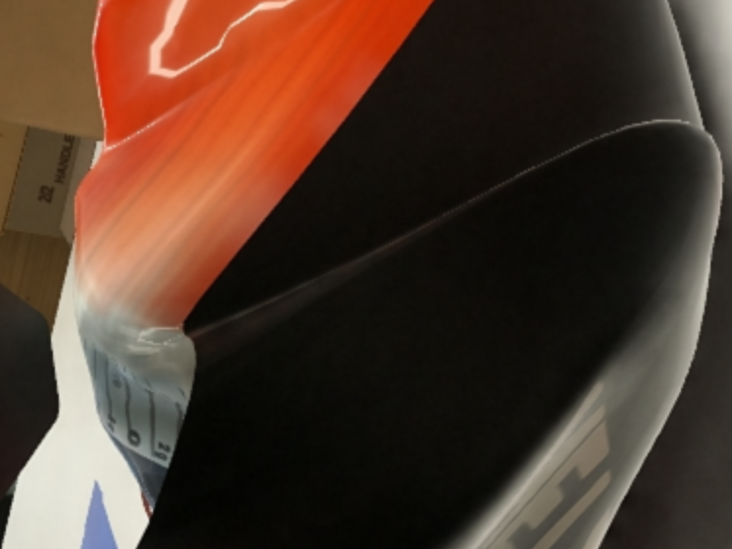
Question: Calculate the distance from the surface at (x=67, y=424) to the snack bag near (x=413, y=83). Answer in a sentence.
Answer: Measured in 3D, the distance from the surface at (x=67, y=424) to the snack bag near (x=413, y=83) is 498 millimeters.

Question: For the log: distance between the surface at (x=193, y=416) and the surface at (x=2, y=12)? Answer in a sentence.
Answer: The surface at (x=193, y=416) and the surface at (x=2, y=12) sit about 363 millimeters from each other.

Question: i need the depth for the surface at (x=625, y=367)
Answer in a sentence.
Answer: The estimated depth of the surface at (x=625, y=367) from the camera is 85 millimeters.

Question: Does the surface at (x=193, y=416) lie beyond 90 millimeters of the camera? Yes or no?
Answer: No

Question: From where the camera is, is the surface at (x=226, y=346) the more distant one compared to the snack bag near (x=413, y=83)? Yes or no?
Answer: No

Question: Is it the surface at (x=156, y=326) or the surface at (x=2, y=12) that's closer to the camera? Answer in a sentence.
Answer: Looking at the surface at (x=156, y=326) and the surface at (x=2, y=12), the camera sits closer to the surface at (x=156, y=326).

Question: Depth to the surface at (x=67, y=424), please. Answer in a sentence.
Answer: The z-distance from the camera to the surface at (x=67, y=424) is 551 millimeters.

